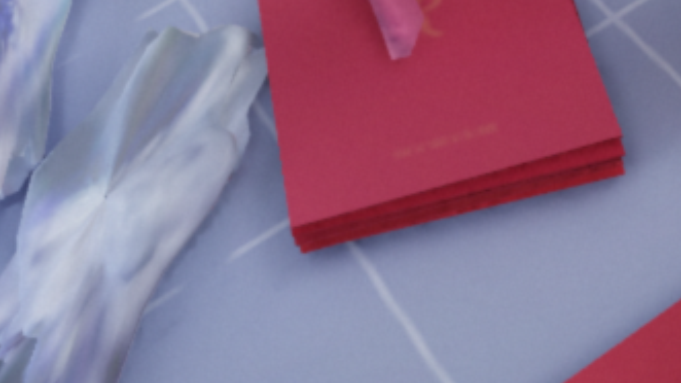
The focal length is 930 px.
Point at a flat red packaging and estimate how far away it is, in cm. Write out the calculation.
Pixel: (490, 27)
Endpoints: (272, 100), (575, 13)
Apparent span = sqrt((575 - 272)^2 + (100 - 13)^2) = 315 px
Physical span: about 13.9 cm
Depth = focal length * physical span / apparent span = 930 * 13.9 / 315 = 41.0 cm
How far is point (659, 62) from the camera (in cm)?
41.9
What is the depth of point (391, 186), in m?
0.38
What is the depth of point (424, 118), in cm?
39.4
